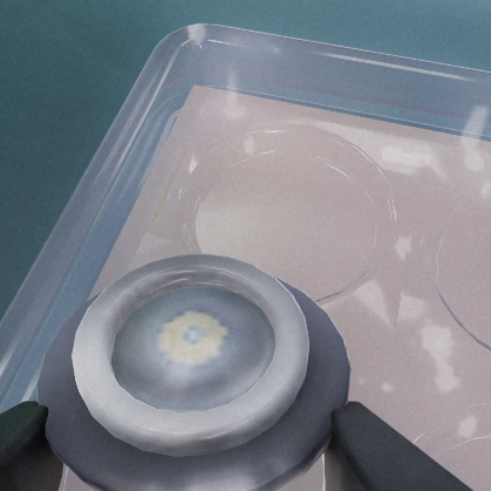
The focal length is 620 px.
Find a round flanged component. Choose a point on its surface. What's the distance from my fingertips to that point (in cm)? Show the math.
Where the fingertips would meet: at (184, 441), depth ≈ 7.9 cm
Round flanged component: at (151, 380), depth ≈ 7.5 cm
Forward = object depth - fingertip depth = 7.5 - 7.9 = -0.4 cm
Right of the fingertips ≈ -0.3 cm
Down from the fingertips ≈ -0.9 cm
Total distance = √(forward² + right² + down²) = √((-0.4)² + (-0.3)² + (-0.9)²) = 1.0 cm
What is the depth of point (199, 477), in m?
0.067
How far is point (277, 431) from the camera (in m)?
0.071
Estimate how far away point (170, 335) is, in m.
0.078
